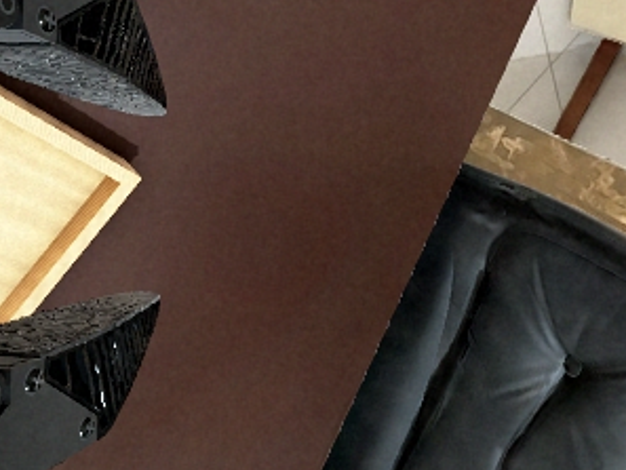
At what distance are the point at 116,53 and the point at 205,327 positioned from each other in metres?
0.352

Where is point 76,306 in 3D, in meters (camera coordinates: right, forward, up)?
(-0.064, 0.176, -0.019)

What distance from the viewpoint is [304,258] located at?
1.671ft

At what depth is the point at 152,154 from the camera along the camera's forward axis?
0.381 m

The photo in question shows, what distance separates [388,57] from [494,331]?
1.018 ft

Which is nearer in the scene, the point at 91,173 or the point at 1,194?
the point at 1,194

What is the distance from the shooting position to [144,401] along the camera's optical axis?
0.487 m

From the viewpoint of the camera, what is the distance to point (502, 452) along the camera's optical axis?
2.013 ft

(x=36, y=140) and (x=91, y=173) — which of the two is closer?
(x=36, y=140)

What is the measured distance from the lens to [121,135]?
363 mm

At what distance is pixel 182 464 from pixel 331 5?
0.407m

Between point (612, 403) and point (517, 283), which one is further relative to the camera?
point (517, 283)

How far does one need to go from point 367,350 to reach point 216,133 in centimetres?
33.1

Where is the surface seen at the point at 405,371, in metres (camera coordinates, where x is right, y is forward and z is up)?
(0.112, 0.709, -0.160)

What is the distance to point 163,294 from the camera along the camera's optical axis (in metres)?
0.442

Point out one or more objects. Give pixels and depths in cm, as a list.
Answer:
- wooden tray (30, 283): 36.0 cm

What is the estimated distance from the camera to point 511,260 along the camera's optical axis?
0.588 m

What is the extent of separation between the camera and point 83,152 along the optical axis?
329mm
